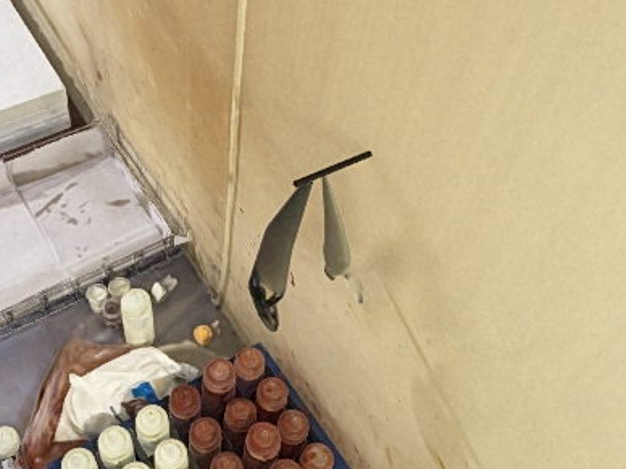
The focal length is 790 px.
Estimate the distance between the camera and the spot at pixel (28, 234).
Estimated at 1.70 m.
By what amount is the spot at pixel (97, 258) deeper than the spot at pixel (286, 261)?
Depth difference is 0.74 m.
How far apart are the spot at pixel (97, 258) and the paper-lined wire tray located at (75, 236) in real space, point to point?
About 0.08 m apart.
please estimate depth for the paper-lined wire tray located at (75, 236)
Its depth is about 1.71 m.
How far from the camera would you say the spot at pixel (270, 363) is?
Depth: 1.50 m.
